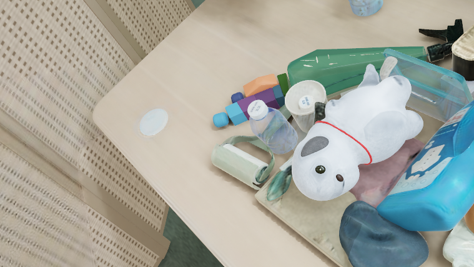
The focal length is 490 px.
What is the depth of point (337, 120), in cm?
76.0
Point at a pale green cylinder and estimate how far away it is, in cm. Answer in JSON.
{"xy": [222, 158], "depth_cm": 92.1}
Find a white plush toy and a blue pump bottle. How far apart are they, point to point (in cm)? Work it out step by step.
White plush toy: pixel (350, 120), depth ~ 74.5 cm
Blue pump bottle: pixel (430, 178), depth ~ 70.4 cm
Offset across the image ~ 13.4 cm
Depth offset = 74.5 - 70.4 = 4.1 cm
Total distance = sqrt(offset across the image**2 + depth offset**2) = sqrt(13.4**2 + 4.1**2) = 14.0 cm
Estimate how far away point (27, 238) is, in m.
1.289
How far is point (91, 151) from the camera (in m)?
1.445
